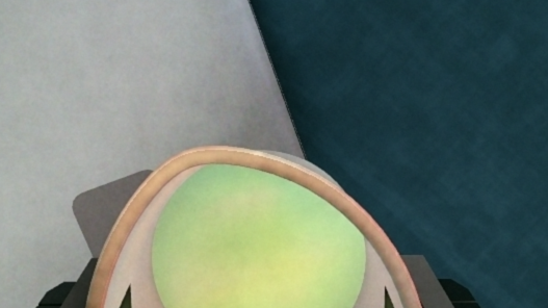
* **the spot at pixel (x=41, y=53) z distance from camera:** 0.228 meters.
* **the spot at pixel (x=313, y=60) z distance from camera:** 0.245 meters.
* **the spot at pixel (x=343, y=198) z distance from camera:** 0.116 meters.
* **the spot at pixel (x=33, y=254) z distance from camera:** 0.242 meters.
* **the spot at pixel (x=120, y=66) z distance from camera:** 0.230 meters.
